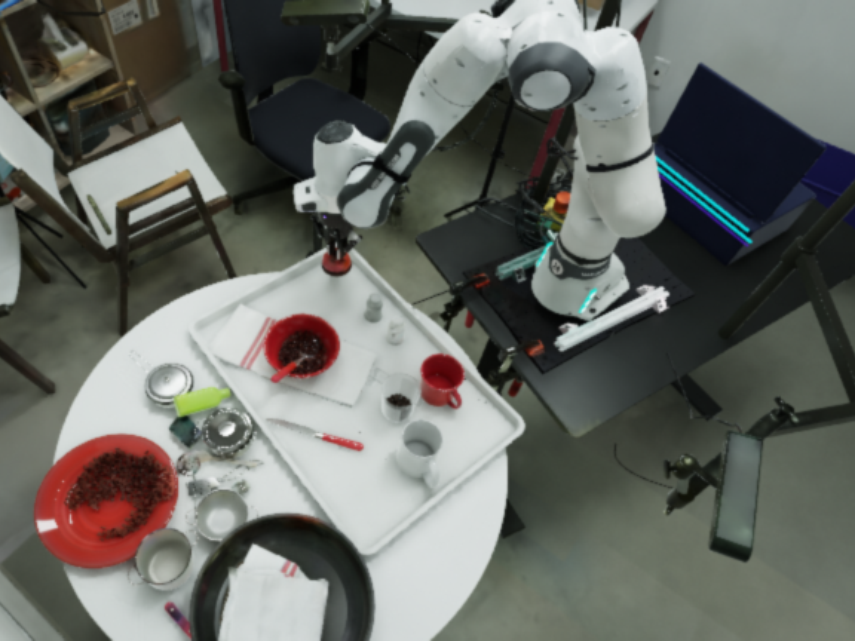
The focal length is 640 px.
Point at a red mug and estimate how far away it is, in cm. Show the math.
Position in the image: (437, 385)
Endpoints: (438, 406), (444, 354)
Apparent size = sqrt((444 - 438)^2 + (406 - 354)^2) = 52 px
Actual size ≈ 11.0 cm
Depth = focal length * actual size / apparent size = 640 * 11.0 / 52 = 135.4 cm
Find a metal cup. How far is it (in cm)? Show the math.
Position in the image: (171, 569)
Endpoints: (135, 554), (194, 563)
Apparent size = sqrt((194 - 135)^2 + (563 - 554)^2) = 60 px
Actual size ≈ 10.3 cm
Depth = focal length * actual size / apparent size = 640 * 10.3 / 60 = 109.9 cm
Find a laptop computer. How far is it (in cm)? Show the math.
Position in the image: (763, 180)
Endpoints: (662, 130), (796, 219)
Apparent size = sqrt((796 - 662)^2 + (219 - 130)^2) = 161 px
Actual size ≈ 39.4 cm
Depth = focal length * actual size / apparent size = 640 * 39.4 / 161 = 156.6 cm
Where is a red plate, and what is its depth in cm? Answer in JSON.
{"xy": [57, 518], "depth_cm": 119.7}
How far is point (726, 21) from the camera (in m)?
2.384
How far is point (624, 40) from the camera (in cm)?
93.8
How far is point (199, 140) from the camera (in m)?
2.927
